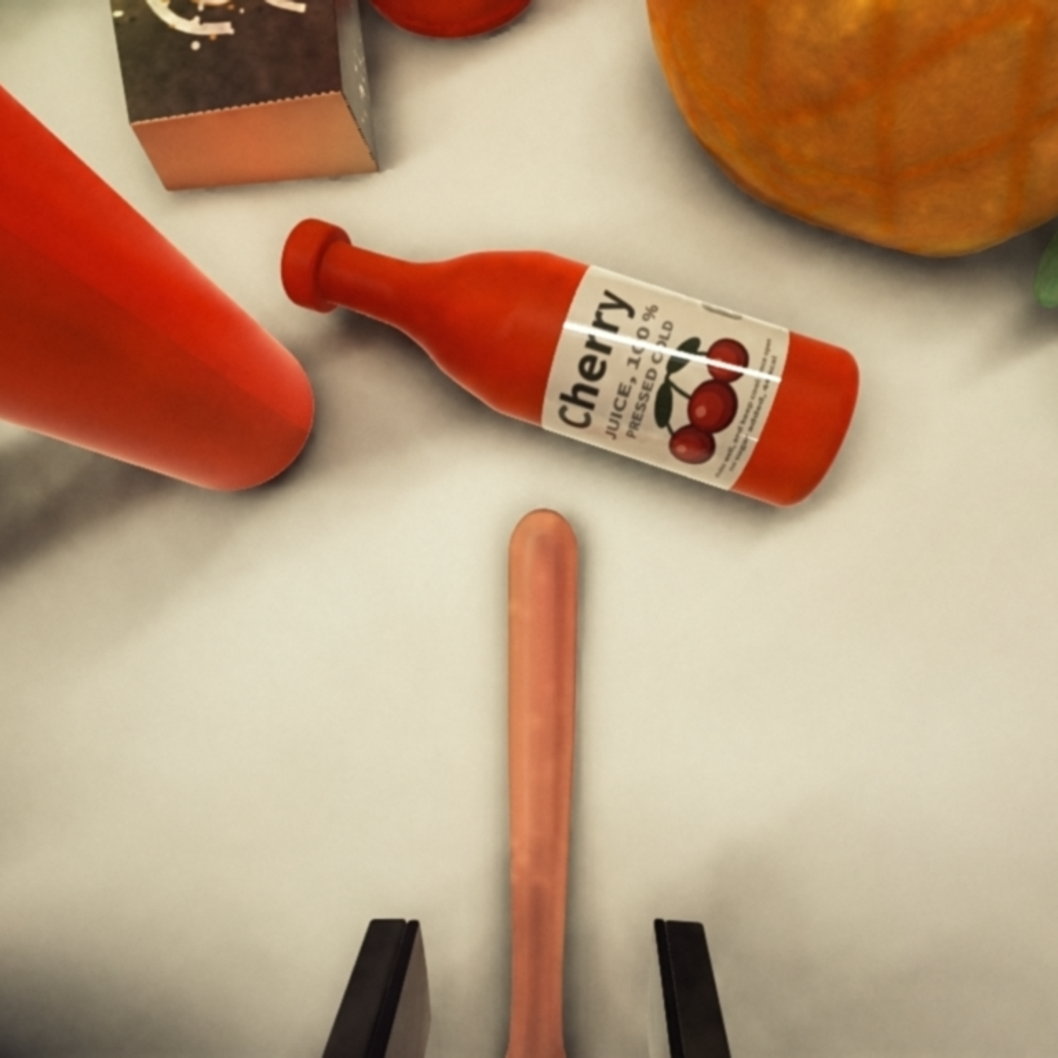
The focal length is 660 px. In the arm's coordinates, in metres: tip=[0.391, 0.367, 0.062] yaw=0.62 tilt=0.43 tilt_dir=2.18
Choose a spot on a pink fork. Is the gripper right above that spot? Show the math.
Pink fork: pixel (535, 621)
Going straight down, the gripper lands at: (540, 904)
Gap right in the picture: about -0.002 m
Gap up in the picture: about 0.053 m
Picture right, in the arm's axes = (cos(yaw), sin(yaw)) = (cos(0.62), sin(0.62)) = (0.814, 0.581)
Picture up, in the arm's axes = (-sin(yaw), cos(yaw)) = (-0.581, 0.814)
Move = gap right * picture right + gap up * picture up = -0.002 * (0.814, 0.581) + 0.053 * (-0.581, 0.814) = (-0.032, 0.042) m
Target = tip + move = (0.391, 0.367) + (-0.032, 0.042) = (0.359, 0.409) m
Distance to move = sqrt((-0.032)^2 + 0.042^2) = 0.053 m
Lined up (within 0.02 m)? 0.053 >= 0.02, so no
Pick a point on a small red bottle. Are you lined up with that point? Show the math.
Small red bottle: pixel (528, 325)
Going straight down, the gripper lands at: (540, 904)
Gap right in the picture: about -0.002 m
Gap up in the picture: about 0.104 m
Picture right, in the arm's axes = (cos(yaw), sin(yaw)) = (cos(0.62), sin(0.62)) = (0.814, 0.581)
Picture up, in the arm's axes = (-sin(yaw), cos(yaw)) = (-0.581, 0.814)
Move = gap right * picture right + gap up * picture up = -0.002 * (0.814, 0.581) + 0.104 * (-0.581, 0.814) = (-0.062, 0.083) m
Target = tip + move = (0.391, 0.367) + (-0.062, 0.083) = (0.329, 0.450) m
Distance to move = sqrt((-0.062)^2 + 0.083^2) = 0.104 m
Lined up (within 0.02 m)? 0.104 >= 0.02, so no
